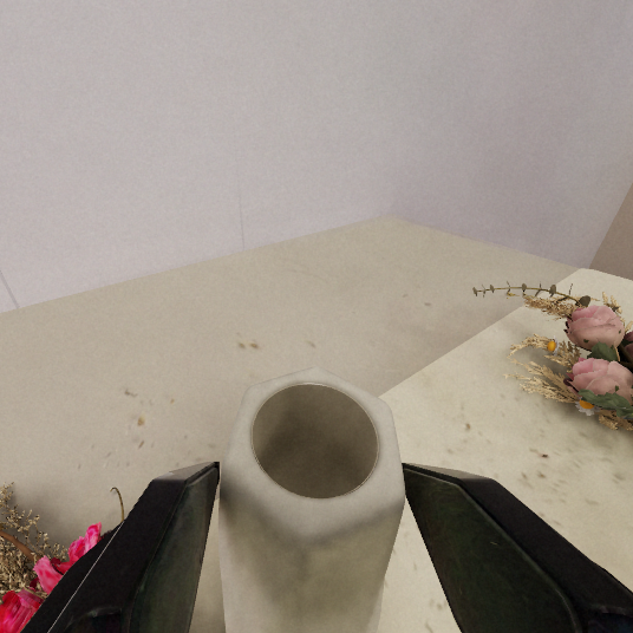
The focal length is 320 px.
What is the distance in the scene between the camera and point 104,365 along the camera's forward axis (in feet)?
1.00

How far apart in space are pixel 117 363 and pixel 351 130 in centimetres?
62.7

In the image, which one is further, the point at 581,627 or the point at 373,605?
the point at 373,605

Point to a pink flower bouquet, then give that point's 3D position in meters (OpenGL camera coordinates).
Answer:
(621, 353), at (0.247, -0.027, -0.307)

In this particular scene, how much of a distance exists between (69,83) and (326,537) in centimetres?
55.2

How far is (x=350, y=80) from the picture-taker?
603 millimetres

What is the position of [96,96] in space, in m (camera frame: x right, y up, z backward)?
(-0.303, 0.301, -0.372)

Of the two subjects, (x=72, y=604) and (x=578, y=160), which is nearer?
(x=72, y=604)

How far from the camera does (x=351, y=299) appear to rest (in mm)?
442

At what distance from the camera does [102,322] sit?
364 mm

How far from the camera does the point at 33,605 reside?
0.377ft

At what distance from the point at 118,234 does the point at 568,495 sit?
59.2 cm

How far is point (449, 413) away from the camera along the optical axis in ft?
0.95

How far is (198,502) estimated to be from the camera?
0.06 m

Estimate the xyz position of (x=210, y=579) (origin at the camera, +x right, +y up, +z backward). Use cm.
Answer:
(-6.2, -14.3, -17.7)

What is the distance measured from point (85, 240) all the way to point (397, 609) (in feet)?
1.81

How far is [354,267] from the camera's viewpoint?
1.737 feet

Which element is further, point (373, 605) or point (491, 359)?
point (491, 359)

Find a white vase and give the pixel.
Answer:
(304, 556)
